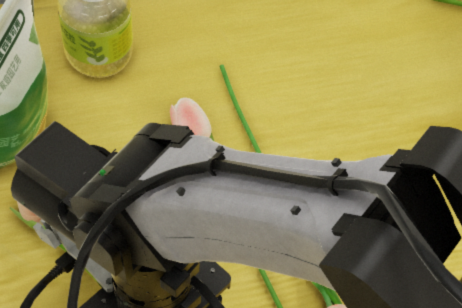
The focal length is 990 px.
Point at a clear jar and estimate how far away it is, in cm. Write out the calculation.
Pixel: (107, 31)
Opposite edges: (62, 39), (133, 39)
Apparent span = 133 − 62 = 71 px
True span ≈ 6.4 cm
Distance = focal length × true span ÷ apparent span = 990 × 6.4 ÷ 71 = 89.2 cm
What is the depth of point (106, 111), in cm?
93.3
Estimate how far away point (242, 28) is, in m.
1.005
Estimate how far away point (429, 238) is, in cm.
47.2
